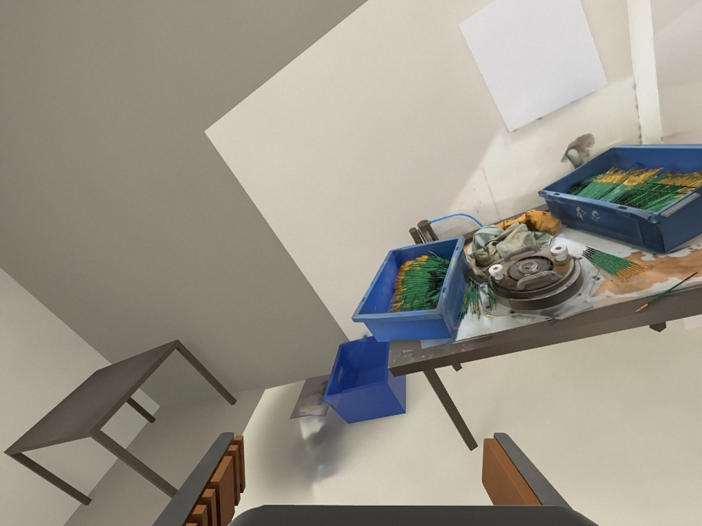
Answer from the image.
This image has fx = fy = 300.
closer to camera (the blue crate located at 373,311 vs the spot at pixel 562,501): The spot at pixel 562,501
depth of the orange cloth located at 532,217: 109.4 centimetres
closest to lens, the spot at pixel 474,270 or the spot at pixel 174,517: The spot at pixel 174,517
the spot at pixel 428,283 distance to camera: 116.2 centimetres
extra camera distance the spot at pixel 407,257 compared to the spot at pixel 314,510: 128.5 centimetres
